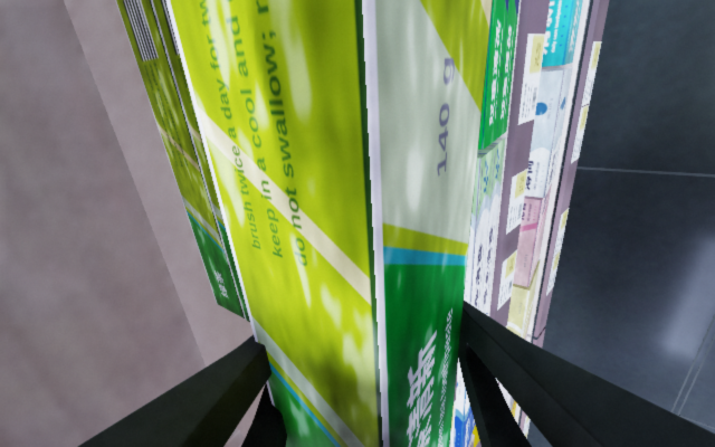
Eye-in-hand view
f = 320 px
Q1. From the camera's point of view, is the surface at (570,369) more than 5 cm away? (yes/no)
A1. Yes.

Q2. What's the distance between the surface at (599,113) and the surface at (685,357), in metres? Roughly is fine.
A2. 0.58

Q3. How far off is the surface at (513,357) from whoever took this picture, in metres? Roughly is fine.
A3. 0.07

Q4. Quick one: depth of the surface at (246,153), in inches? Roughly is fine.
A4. 2

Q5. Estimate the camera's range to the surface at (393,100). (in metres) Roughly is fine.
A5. 0.04

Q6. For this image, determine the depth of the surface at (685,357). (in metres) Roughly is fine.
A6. 0.72

